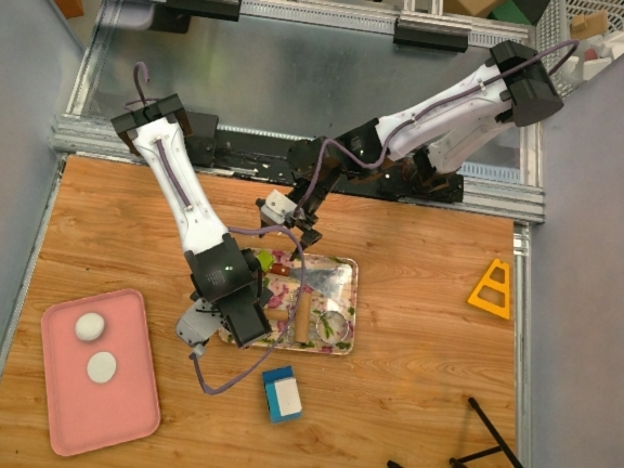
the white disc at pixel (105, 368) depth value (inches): 31.1
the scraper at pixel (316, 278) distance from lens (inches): 34.8
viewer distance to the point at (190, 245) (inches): 18.6
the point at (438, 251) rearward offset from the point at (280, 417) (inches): 6.2
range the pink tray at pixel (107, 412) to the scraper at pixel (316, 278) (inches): 20.7
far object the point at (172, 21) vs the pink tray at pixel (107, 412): point at (172, 21)
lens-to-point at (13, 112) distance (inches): 30.2
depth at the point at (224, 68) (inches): 39.5
